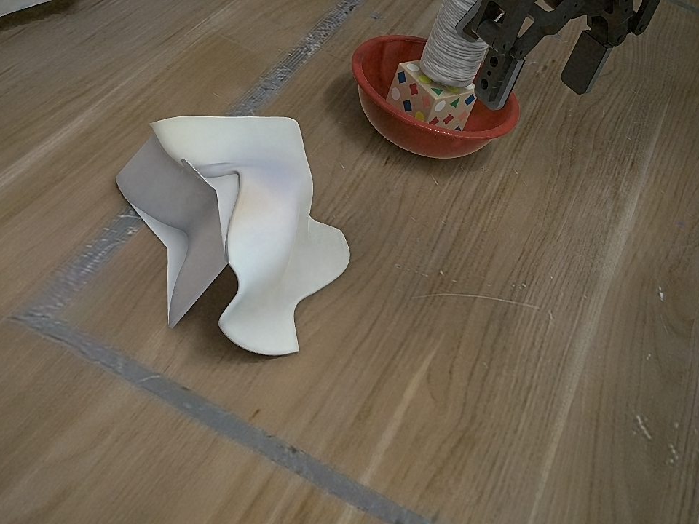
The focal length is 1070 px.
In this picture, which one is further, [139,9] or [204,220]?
[139,9]

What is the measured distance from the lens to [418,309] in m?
0.832

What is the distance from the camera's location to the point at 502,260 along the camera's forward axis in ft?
2.993

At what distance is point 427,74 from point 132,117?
0.266 meters

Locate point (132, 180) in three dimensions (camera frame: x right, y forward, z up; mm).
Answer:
(-166, 815, 63)

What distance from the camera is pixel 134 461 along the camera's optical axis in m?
0.648

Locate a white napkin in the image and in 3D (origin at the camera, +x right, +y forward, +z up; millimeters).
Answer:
[212,188], at (-101, 782, 54)

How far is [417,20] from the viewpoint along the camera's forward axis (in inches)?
47.42

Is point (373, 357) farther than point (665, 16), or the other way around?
point (665, 16)

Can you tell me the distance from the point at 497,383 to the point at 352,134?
0.999 feet

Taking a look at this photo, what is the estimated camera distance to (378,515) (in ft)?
2.207

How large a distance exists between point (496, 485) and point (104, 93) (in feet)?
1.557

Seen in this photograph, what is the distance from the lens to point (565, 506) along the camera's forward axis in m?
0.726

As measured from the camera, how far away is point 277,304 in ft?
2.513

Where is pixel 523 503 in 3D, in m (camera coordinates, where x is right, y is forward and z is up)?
(0.116, 0.716, -0.161)

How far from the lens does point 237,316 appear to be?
0.703 metres

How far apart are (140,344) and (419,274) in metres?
0.251

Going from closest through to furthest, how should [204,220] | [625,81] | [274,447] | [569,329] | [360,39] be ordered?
1. [274,447]
2. [204,220]
3. [569,329]
4. [360,39]
5. [625,81]
